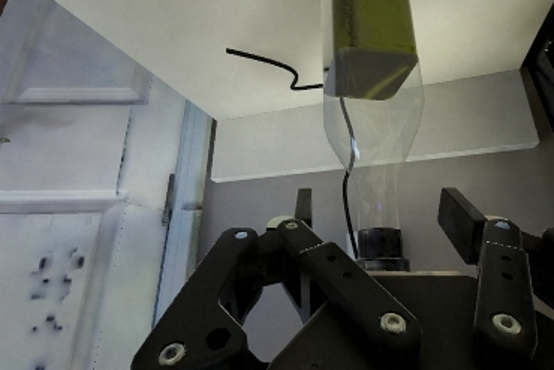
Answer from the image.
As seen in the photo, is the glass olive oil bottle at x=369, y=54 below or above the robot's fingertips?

above

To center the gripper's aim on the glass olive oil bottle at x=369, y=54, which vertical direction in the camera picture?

up

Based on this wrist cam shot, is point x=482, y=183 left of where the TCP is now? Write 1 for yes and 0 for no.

0

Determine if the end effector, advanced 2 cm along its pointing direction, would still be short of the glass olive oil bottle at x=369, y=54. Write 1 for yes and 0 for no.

1

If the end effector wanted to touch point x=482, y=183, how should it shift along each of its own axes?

18.9 cm right / 8.6 cm down / 22.0 cm forward

